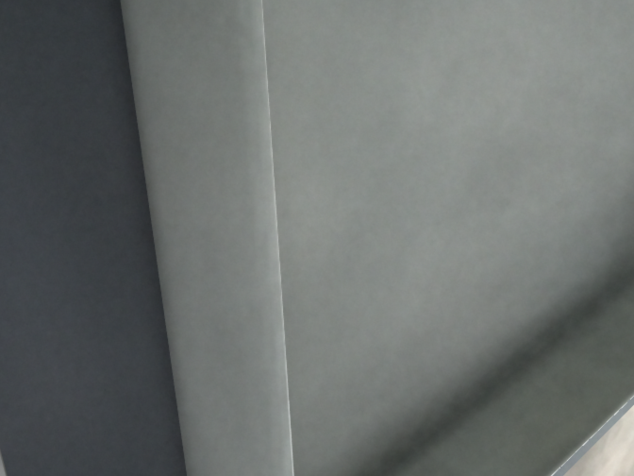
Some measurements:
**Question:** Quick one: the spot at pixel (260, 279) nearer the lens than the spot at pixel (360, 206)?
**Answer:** Yes

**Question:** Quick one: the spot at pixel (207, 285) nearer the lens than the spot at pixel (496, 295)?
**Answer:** Yes

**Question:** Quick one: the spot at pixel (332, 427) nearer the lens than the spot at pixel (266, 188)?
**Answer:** No

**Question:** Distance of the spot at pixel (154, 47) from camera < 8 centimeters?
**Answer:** No

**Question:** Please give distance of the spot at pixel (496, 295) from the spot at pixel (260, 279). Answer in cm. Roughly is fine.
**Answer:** 18 centimeters

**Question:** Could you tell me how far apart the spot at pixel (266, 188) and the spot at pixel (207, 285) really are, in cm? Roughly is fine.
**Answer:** 4 centimeters

